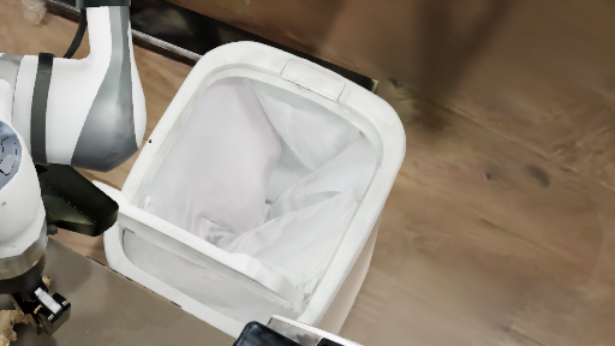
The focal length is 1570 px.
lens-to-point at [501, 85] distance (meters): 2.75
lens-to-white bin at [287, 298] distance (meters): 1.88
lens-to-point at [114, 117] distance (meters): 1.39
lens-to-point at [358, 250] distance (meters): 2.07
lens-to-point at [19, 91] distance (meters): 1.39
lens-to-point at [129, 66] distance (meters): 1.41
